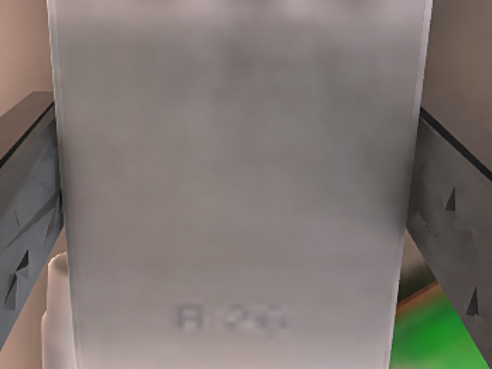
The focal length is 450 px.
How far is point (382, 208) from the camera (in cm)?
5.9
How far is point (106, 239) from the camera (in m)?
0.06
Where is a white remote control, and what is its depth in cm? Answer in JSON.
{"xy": [211, 252], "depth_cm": 6.1}
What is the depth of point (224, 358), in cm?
6.5
